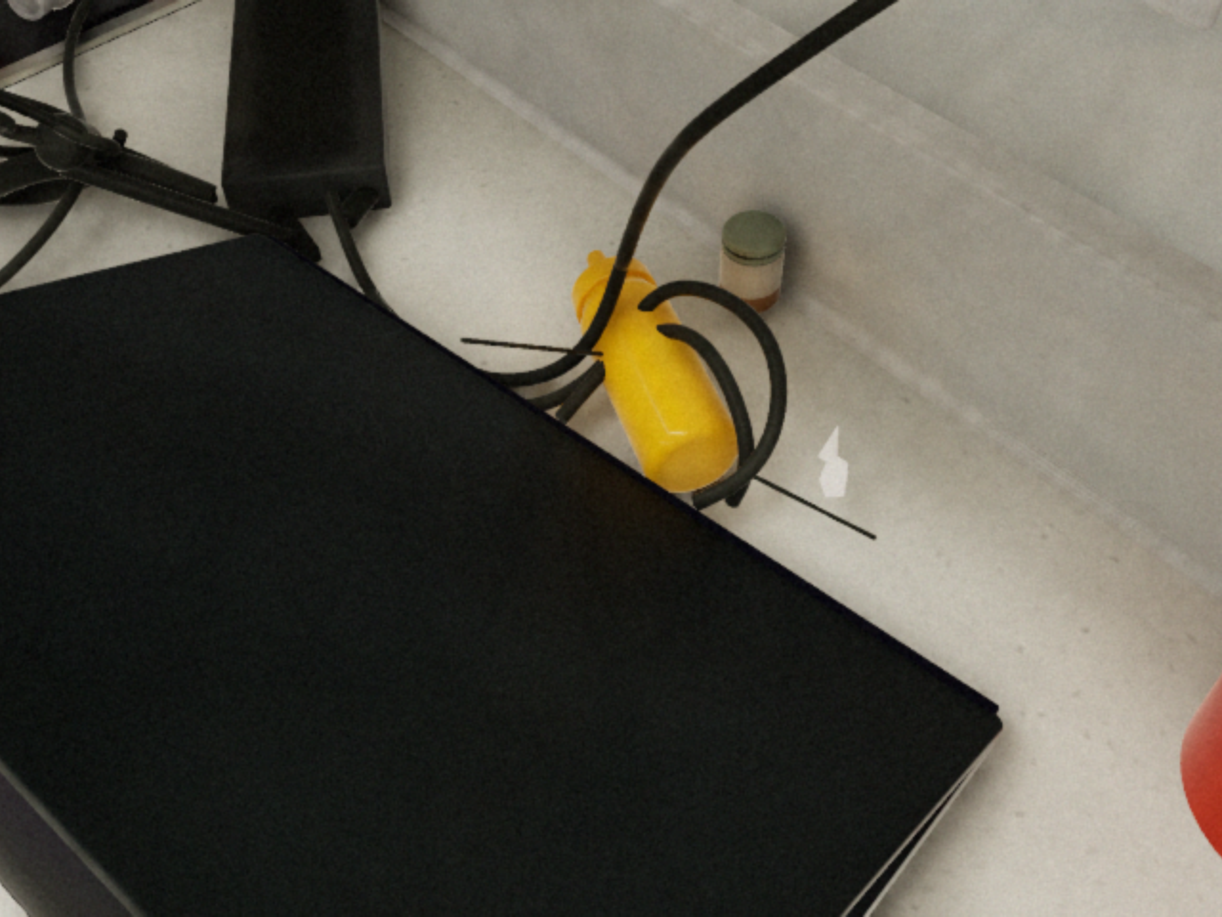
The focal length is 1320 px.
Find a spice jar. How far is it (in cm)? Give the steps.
Location: (764, 245)
Edge pixels: (720, 258), (782, 263)
Size in pixels = √((782 - 720)² + (263 - 258)²) = 62 px
True size ≈ 2.5 cm
Distance from the camera = focal length × true size / size in pixels = 1320 × 2.5 / 62 = 53.2 cm
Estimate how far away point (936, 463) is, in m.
0.494
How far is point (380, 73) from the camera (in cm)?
62.4
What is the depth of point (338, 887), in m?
0.303
